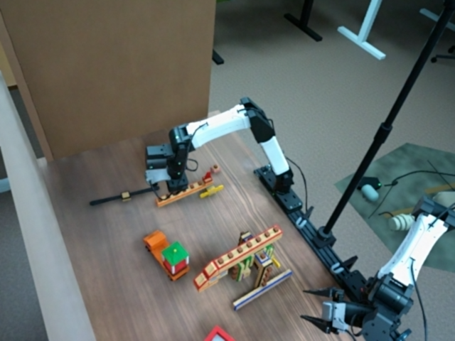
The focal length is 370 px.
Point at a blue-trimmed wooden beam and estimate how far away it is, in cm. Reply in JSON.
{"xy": [272, 284], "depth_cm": 117.1}
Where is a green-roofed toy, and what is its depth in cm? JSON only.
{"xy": [176, 257], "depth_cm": 110.7}
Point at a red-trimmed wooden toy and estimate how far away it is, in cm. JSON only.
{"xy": [200, 283], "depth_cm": 102.1}
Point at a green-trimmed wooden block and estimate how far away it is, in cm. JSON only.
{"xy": [236, 276], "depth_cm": 115.3}
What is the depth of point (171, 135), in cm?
109.2
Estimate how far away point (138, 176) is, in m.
1.459
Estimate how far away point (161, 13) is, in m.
1.278
